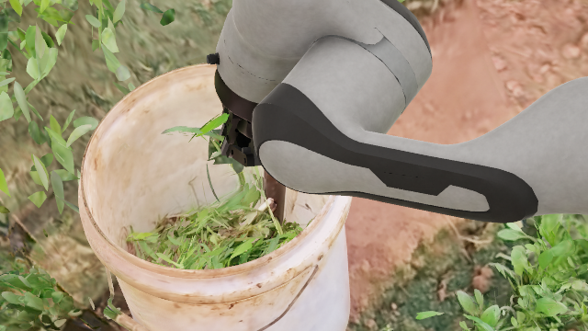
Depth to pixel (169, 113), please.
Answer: 2.44 metres
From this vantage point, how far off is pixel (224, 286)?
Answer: 2.26 metres
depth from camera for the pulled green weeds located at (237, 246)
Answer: 2.46 metres
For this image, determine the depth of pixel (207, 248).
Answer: 2.47 metres
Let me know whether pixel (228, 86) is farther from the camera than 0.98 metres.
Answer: yes
